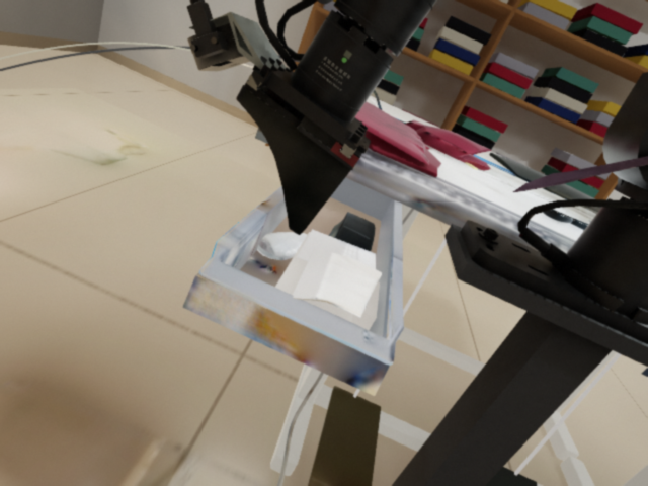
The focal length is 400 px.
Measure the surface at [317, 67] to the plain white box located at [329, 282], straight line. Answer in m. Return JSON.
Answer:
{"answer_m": 0.15}
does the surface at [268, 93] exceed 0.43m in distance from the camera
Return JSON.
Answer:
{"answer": false}
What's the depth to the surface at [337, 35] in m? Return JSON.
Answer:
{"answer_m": 0.27}
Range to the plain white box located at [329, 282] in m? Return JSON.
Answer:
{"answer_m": 0.24}
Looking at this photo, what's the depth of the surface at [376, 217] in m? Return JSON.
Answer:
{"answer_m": 0.53}
